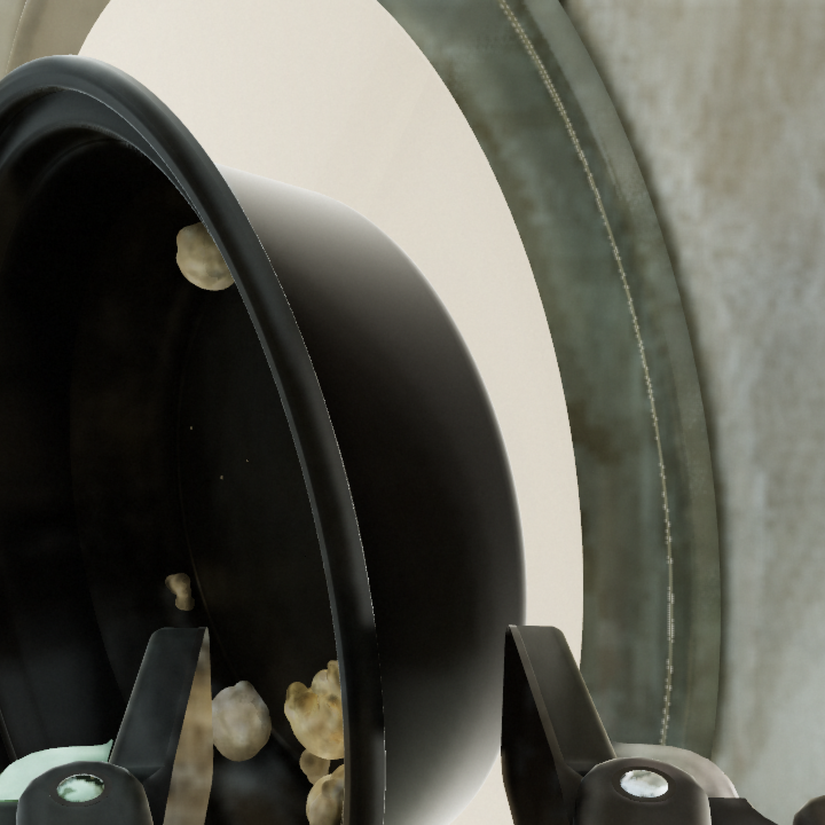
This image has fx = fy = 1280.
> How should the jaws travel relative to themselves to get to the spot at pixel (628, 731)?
Right: 1.7 inches / down: 0.8 inches / forward: 1.1 inches
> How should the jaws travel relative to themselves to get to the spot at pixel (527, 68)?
Right: 1.0 inches / up: 3.2 inches / forward: 2.0 inches
